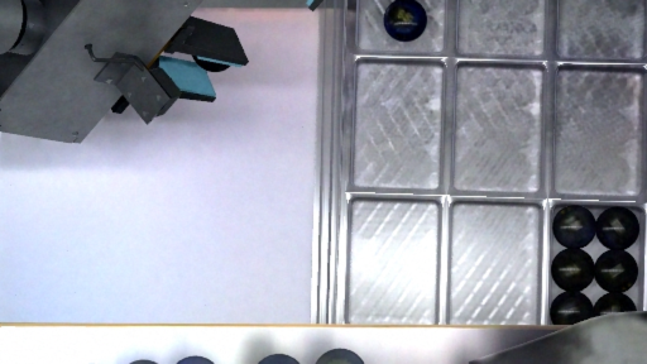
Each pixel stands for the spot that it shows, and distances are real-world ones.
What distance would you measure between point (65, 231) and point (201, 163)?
4.34 inches

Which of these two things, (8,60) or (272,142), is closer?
(8,60)

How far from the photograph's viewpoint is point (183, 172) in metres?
1.869

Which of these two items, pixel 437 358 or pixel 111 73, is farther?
pixel 111 73

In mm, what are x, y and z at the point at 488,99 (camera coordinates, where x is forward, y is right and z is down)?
(1859, 119, -60)

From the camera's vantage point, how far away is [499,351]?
148.1 cm

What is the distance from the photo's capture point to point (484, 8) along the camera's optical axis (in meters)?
1.866

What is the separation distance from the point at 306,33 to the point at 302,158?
0.301ft

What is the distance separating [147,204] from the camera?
6.125 feet

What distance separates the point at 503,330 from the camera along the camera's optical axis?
4.878ft

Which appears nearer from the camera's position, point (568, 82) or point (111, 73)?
point (111, 73)

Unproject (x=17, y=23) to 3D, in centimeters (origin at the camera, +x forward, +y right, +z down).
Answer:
(160.1, -19.0, -9.8)

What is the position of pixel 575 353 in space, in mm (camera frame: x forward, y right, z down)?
(1480, 144, 98)

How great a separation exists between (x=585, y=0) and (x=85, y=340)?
0.543 m

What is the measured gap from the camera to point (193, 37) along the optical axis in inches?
66.72

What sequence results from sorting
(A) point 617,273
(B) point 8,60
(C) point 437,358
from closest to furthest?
(C) point 437,358, (B) point 8,60, (A) point 617,273

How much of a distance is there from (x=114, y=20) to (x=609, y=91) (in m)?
0.412

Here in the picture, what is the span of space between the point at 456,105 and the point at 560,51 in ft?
0.277

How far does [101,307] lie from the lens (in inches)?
73.21

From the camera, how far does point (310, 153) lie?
6.131ft

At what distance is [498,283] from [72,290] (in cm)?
30.6

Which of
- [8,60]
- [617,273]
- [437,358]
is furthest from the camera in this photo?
[617,273]

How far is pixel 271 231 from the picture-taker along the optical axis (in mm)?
1863
